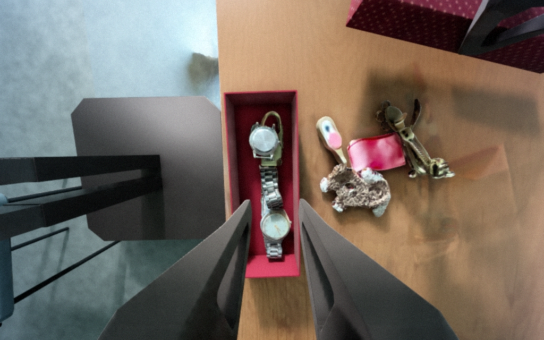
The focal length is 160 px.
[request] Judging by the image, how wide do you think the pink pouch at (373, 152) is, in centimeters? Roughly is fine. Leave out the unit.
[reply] 4
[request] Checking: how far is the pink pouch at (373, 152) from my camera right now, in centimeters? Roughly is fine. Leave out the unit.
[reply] 17
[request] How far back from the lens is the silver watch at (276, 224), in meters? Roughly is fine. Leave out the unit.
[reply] 0.17
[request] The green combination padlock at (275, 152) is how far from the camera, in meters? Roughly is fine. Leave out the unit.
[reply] 0.16
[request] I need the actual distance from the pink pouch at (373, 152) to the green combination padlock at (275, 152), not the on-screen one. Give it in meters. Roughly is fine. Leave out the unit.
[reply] 0.10
